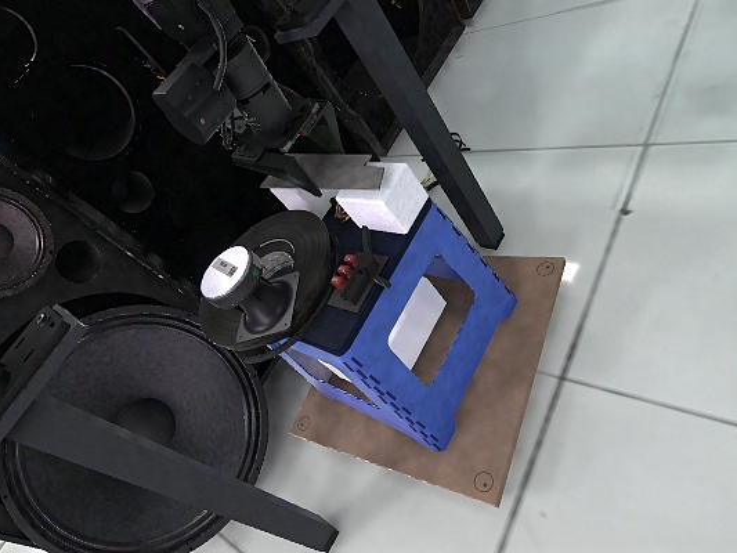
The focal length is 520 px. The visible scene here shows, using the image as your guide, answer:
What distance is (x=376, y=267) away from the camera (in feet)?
2.14

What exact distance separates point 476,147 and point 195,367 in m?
0.81

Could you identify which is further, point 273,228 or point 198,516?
point 198,516

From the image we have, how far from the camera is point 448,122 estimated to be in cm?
136.5

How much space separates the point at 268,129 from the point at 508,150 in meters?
0.71

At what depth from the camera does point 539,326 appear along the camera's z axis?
0.82 m

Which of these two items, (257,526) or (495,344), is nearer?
(257,526)

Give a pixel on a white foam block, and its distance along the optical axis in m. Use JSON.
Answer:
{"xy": [404, 197], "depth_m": 0.653}

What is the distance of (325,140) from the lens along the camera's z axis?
71.0cm

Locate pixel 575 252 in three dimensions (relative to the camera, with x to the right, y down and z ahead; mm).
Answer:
(370, -43, 945)

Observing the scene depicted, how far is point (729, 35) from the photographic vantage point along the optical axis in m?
1.05

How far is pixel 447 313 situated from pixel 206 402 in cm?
49.6

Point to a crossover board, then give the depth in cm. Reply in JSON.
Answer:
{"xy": [360, 285], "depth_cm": 63.7}

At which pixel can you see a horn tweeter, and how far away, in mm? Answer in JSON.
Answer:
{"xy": [244, 273], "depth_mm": 603}

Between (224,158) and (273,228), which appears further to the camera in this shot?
(224,158)

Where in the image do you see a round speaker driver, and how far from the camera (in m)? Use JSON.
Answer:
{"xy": [3, 228], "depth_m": 0.764}

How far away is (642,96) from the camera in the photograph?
3.520 feet

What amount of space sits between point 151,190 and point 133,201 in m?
0.07

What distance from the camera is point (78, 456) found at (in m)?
0.54

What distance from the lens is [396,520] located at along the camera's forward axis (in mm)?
835

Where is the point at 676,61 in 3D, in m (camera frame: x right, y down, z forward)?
(0.623, -0.435, 1.078)
